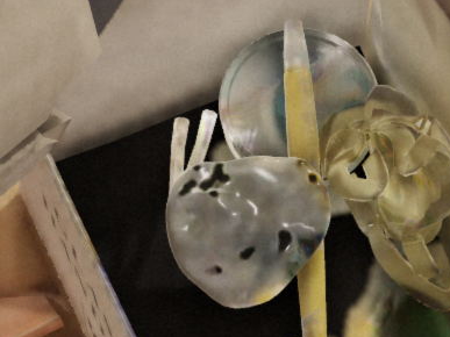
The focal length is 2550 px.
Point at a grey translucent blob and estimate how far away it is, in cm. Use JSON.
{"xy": [226, 232], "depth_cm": 58.8}
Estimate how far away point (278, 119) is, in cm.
61.7
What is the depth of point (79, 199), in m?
0.62
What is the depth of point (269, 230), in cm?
59.1
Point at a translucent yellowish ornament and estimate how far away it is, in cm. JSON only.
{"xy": [408, 194], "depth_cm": 59.6}
